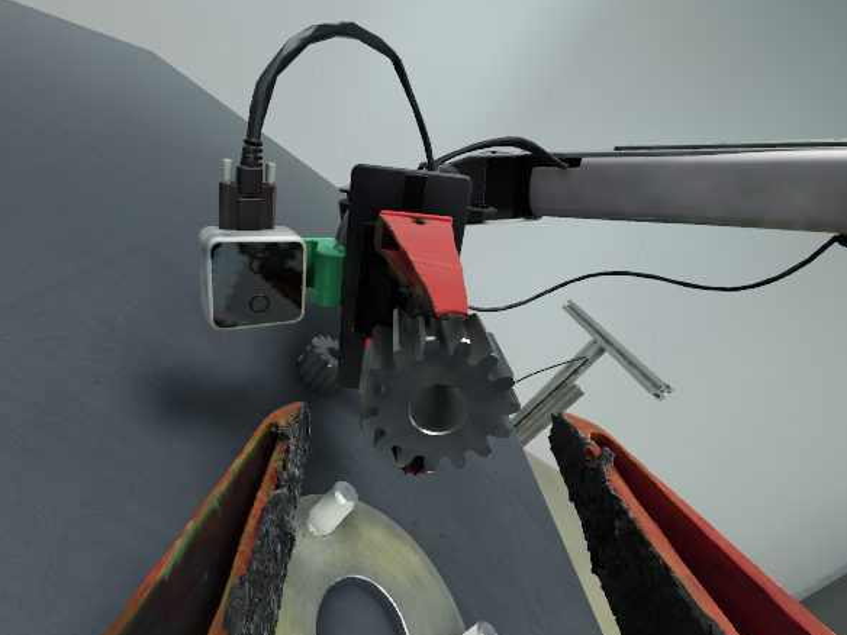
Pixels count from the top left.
> Along the approach direction, how far must the gripper still advance to reach the surface at (9, 225)? No need to be exact.
7 inches
> Is the surface at (269, 309) leftward or rightward of the gripper?
left
> how far do I still have to push forward to be even with the surface at (269, 309)
No need to be exact.
3 inches
